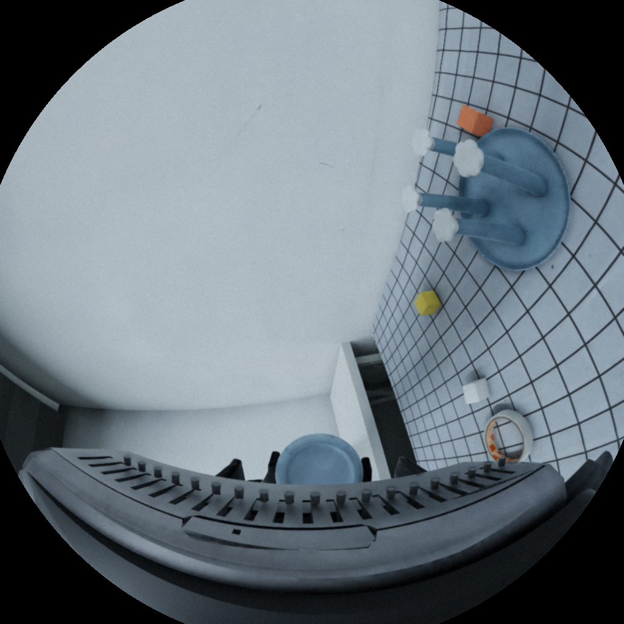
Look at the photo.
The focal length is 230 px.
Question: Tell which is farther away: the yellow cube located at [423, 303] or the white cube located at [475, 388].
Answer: the yellow cube

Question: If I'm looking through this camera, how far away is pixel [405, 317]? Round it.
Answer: 53 cm

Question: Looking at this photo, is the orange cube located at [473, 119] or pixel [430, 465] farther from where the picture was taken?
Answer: pixel [430, 465]

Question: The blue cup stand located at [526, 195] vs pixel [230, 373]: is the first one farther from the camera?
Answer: no

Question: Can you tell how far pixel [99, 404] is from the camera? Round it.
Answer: 101 cm

